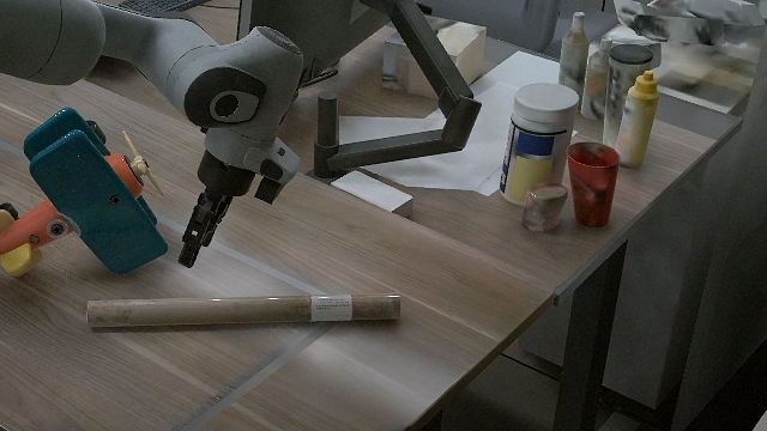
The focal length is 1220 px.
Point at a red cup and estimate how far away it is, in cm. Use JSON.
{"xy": [589, 200], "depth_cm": 205.3}
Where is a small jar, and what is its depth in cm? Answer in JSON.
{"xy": [547, 210], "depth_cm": 202.7}
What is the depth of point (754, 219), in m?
2.677
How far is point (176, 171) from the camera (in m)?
2.114
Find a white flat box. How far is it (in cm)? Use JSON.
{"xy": [374, 195], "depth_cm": 208.0}
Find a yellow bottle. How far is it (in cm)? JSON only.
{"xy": [628, 149], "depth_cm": 223.3}
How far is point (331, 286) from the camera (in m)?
1.848
